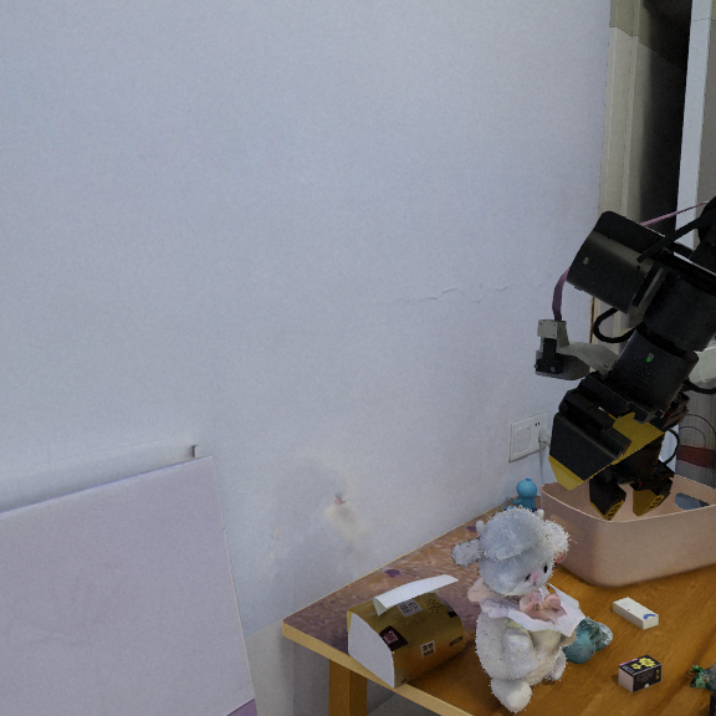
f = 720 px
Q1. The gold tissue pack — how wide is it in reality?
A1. 141 mm.

